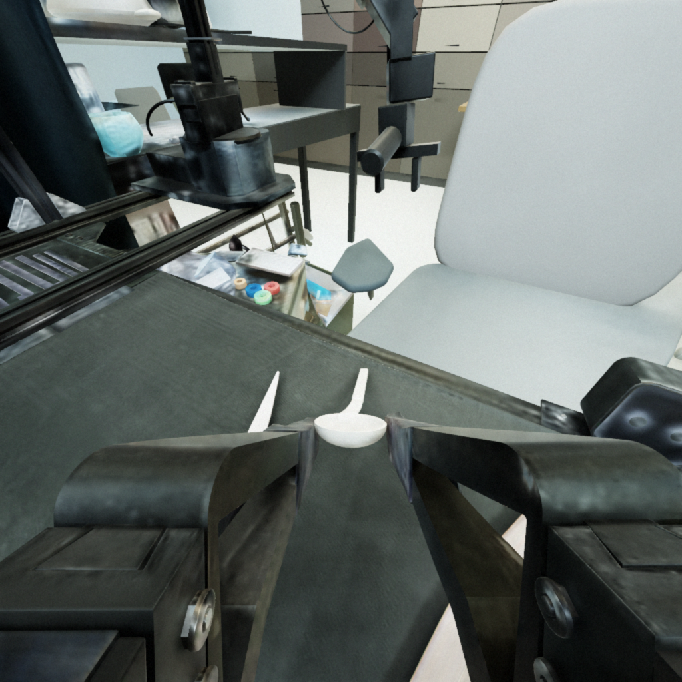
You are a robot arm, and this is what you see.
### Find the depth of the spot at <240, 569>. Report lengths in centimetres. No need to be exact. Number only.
6

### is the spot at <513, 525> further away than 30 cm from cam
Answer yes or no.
no

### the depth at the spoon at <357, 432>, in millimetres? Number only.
91

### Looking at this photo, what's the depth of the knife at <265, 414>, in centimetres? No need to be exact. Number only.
17

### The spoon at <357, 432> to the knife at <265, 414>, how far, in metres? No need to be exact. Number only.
0.10

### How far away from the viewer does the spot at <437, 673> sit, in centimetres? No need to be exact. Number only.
10

